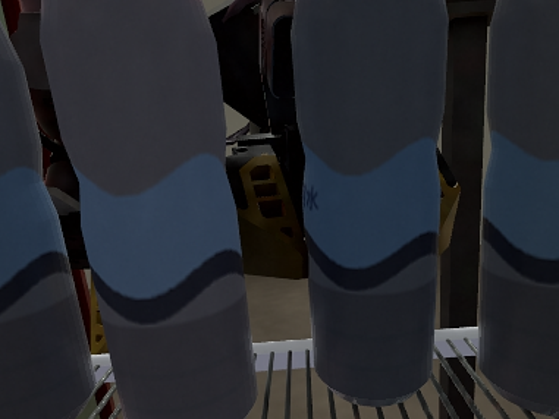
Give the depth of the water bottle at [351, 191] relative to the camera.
Around 142 mm.
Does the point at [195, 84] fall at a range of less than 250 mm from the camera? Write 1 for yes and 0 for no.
1
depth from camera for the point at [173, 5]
Around 131 mm.
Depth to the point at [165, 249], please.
Around 134 mm.
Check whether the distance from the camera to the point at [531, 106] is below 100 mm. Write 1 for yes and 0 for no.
0
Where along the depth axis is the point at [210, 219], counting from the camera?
Around 142 mm.
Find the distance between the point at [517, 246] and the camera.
Around 144 mm.
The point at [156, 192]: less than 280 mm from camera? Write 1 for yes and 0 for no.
1
